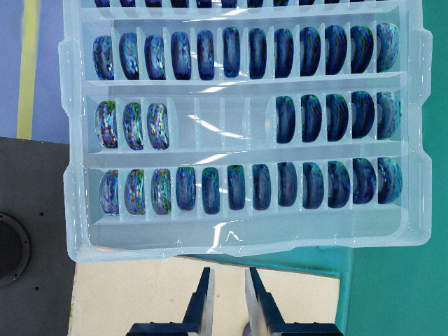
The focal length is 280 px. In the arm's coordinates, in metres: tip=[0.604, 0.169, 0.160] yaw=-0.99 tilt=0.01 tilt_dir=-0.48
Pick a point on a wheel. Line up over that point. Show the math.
Wheel: at (386, 180)
Spot straight below the gripper: (227, 248)
Gap right in the image ≈ 0.139 m
Gap up in the image ≈ 0.066 m
Image right, in the arm's axes = (cos(yaw), sin(yaw)) = (cos(-0.99), sin(-0.99)) = (0.549, -0.836)
Image up, in the arm's axes = (-sin(yaw), cos(yaw)) = (0.836, 0.549)
Move = gap right × image right + gap up × image up = 0.139 × (0.549, -0.836) + 0.066 × (0.836, 0.549) = (0.131, -0.080) m
Target = tip + move = (0.604, 0.169) + (0.131, -0.080) = (0.735, 0.089) m
Length of the move = √(0.131² + (-0.080)²) = 0.153 m
Already lined up (within 0.02 m)? 0.153 ≥ 0.02, so no
